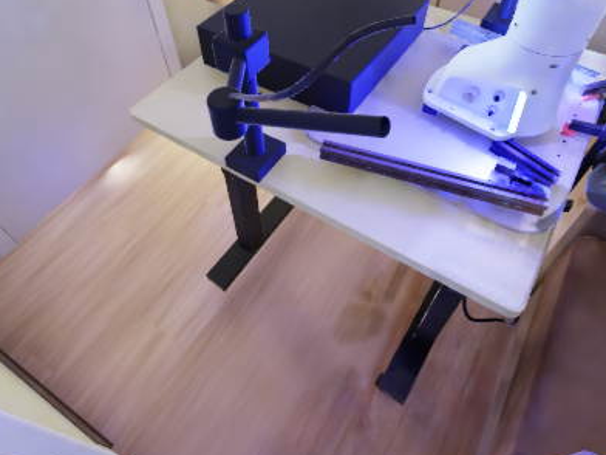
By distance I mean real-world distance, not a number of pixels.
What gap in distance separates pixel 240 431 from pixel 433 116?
3.142ft

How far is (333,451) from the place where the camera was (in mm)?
1185

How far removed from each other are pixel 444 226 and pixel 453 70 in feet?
0.904

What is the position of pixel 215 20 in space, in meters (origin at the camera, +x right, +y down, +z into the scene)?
(-0.180, -0.422, 0.845)

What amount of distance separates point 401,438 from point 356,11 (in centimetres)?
106.8

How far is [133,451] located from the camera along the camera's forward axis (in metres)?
1.181

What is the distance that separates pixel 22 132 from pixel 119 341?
2.473 ft

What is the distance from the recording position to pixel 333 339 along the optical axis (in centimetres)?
134.9

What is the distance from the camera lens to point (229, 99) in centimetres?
44.6

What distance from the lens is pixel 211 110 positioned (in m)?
0.445

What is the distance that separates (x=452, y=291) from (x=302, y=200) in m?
0.431

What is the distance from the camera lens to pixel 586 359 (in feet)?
2.741

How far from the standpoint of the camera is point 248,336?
4.442 ft

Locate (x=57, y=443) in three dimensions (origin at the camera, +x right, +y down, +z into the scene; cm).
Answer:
(-49.8, 43.1, 87.4)

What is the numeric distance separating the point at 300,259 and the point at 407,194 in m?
0.833

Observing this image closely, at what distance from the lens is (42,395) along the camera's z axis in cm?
116.0

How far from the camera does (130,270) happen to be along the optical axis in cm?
148.2

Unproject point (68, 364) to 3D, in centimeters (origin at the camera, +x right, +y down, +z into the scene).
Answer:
(-71.8, 41.1, 130.6)
